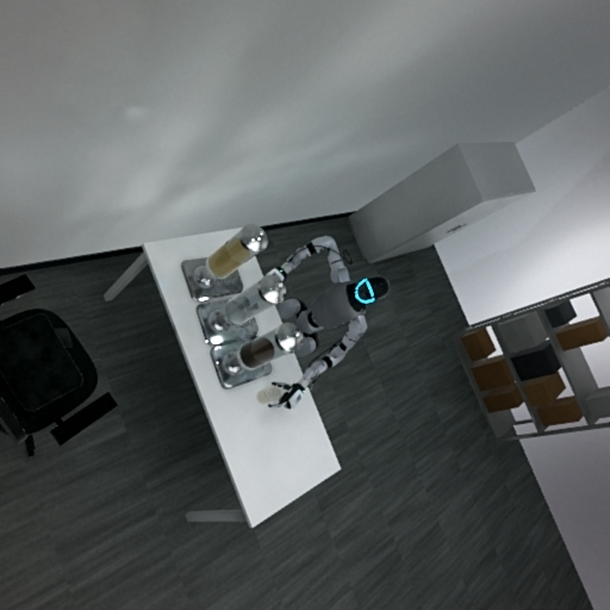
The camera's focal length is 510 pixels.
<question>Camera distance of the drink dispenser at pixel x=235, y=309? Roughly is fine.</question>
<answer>Approximately 7 feet.</answer>
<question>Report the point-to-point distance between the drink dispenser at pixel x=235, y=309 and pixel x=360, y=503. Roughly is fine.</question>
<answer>Approximately 7 feet.</answer>
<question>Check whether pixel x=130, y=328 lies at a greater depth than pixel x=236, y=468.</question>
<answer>Yes.</answer>
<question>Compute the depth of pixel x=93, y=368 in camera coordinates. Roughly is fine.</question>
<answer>Approximately 8 feet.</answer>
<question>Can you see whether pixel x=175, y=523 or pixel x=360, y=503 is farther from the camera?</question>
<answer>Pixel x=360, y=503.</answer>
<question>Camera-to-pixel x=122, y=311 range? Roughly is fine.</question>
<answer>Approximately 10 feet.</answer>
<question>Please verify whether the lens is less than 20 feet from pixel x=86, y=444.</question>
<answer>Yes.</answer>
